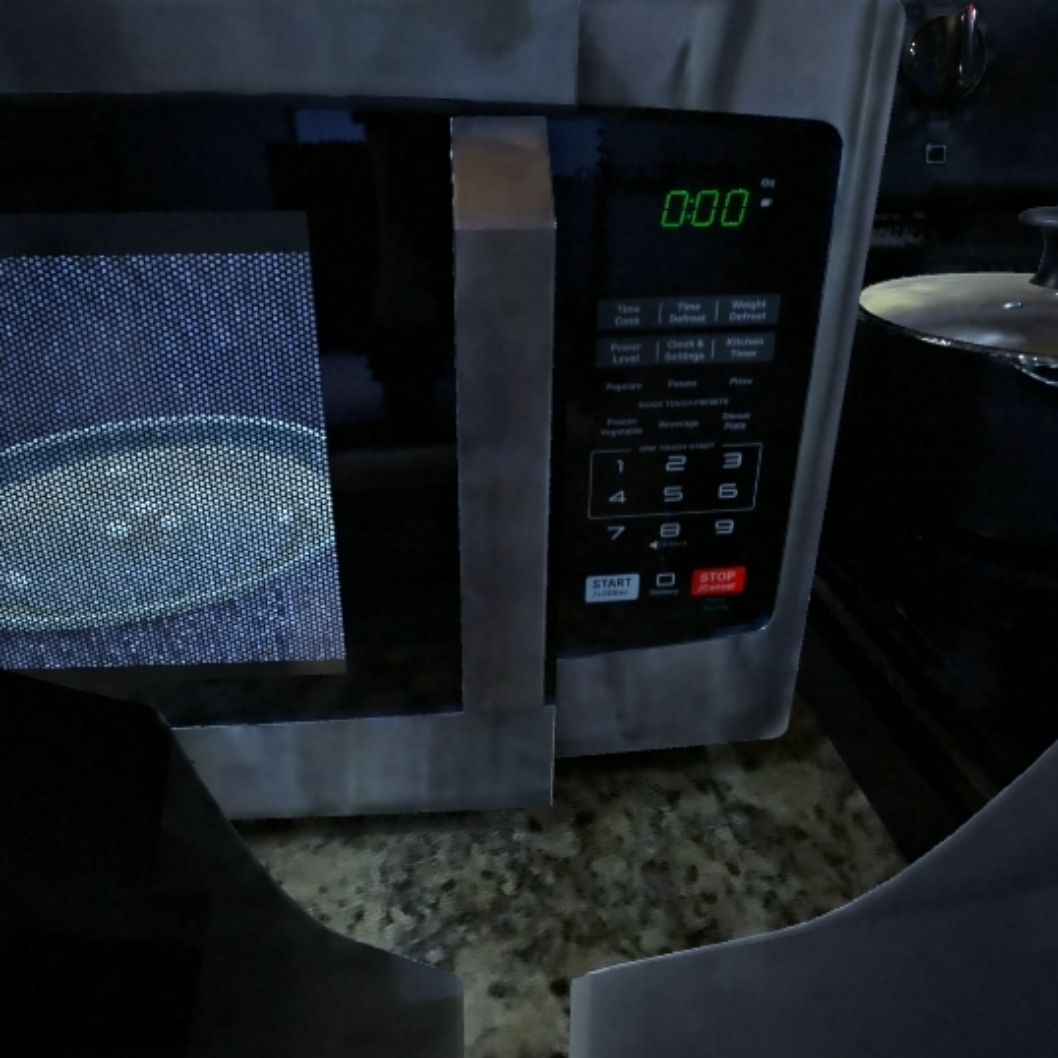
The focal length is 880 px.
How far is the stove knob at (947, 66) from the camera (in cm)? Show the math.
Real span ≈ 5.0 cm
Opposite edges: (933, 17), (957, 99)
Apparent span = √((957 − 933)² + (99 − 17)²) = 85 px
Depth = focal length × real span / apparent span = 880 × 5.0 / 85 = 51.8 cm
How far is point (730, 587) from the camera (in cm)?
32.6
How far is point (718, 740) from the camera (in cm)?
35.4
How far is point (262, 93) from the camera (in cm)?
21.9
